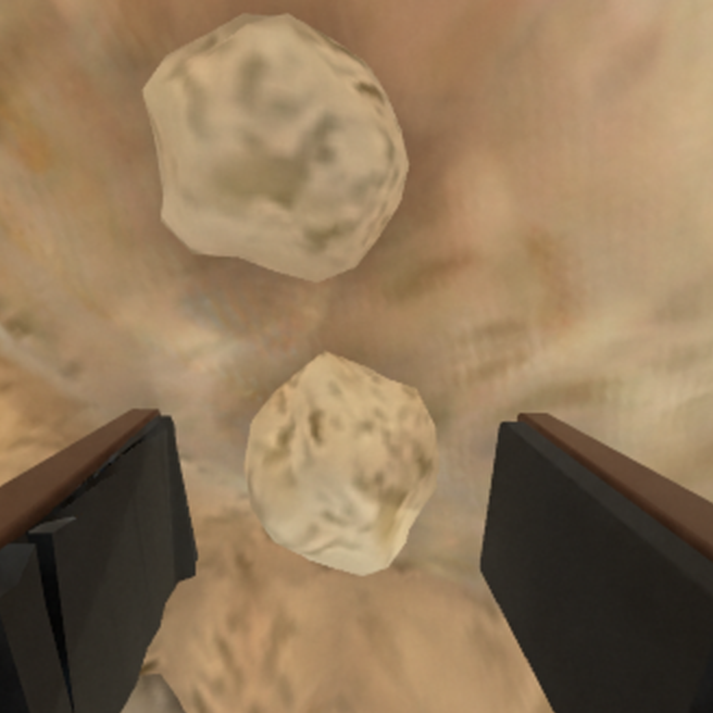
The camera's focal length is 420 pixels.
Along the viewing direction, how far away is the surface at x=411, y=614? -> That's 83 millimetres.
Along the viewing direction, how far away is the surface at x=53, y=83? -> That's 62 millimetres.
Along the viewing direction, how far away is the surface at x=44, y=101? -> That's 62 millimetres.
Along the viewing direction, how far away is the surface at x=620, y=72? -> That's 67 millimetres.
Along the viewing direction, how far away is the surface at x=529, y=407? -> That's 80 millimetres.
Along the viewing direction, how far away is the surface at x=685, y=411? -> That's 82 millimetres.
